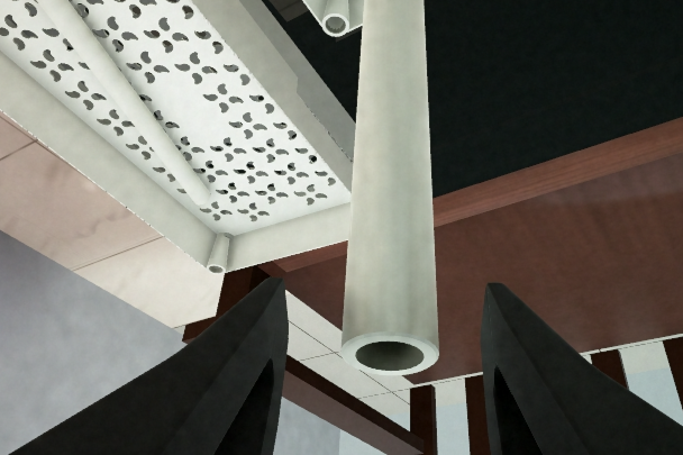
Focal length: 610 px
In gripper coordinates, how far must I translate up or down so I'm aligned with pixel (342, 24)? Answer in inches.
Down by 1.7 in
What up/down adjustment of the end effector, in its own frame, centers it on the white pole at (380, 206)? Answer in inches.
Up by 0.6 in
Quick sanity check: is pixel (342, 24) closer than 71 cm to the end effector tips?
Yes
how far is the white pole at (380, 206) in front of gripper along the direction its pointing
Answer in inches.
Approx. 0.4 in
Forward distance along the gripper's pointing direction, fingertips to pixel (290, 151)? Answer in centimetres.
Approx. 37.6 cm
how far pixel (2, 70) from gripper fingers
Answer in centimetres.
Approx. 44.4 cm
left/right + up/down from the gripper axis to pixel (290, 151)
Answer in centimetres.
Left by 8.4 cm, down by 16.3 cm
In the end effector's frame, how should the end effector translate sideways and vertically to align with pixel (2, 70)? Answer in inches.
Left by 11.2 in, down by 3.1 in
